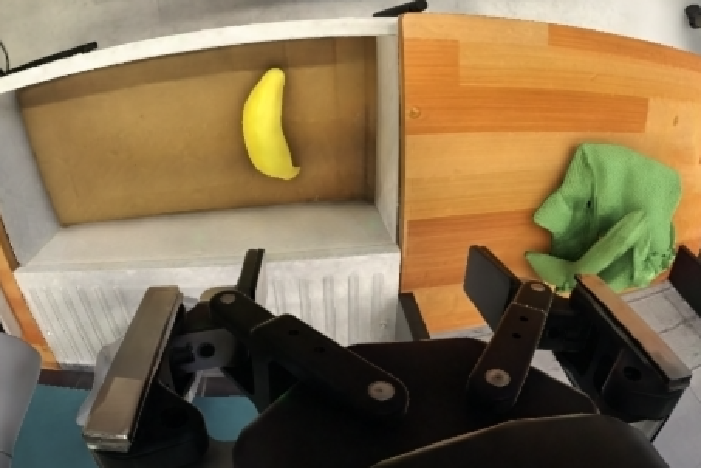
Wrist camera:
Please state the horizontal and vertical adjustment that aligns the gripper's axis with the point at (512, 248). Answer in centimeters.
13.7 to the right and 4.2 down

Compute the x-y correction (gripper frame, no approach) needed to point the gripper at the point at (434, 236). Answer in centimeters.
6.6 to the right and 2.9 down

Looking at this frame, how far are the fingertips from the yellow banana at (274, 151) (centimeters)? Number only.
16.2

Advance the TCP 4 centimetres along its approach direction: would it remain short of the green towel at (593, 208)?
yes

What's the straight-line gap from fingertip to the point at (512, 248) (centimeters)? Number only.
17.3

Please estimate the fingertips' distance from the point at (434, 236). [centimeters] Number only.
11.9

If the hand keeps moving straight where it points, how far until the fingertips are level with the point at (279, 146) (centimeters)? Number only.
15.6

